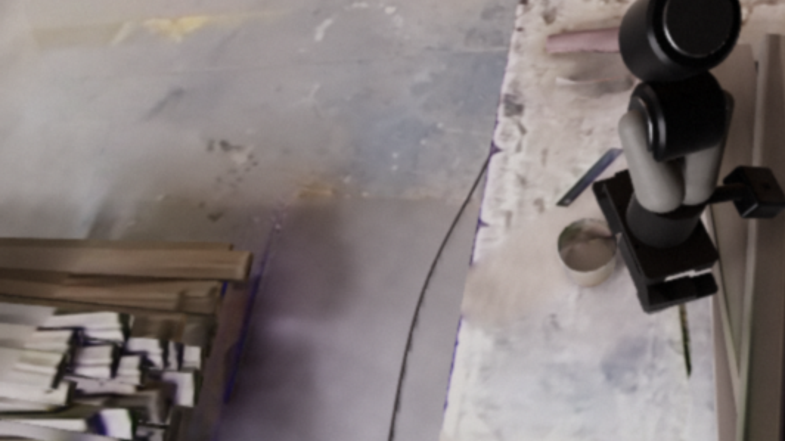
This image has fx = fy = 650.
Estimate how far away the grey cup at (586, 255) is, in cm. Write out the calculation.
Actual span ≈ 7.6 cm
Edges: (586, 218), (586, 287)
Span in the image = 287 - 218 = 69 px
Depth = focal length × actual span / span in the image = 650 × 7.6 / 69 = 71.6 cm
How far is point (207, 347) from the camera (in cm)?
150.3
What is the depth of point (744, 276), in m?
0.65
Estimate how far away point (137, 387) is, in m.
1.37
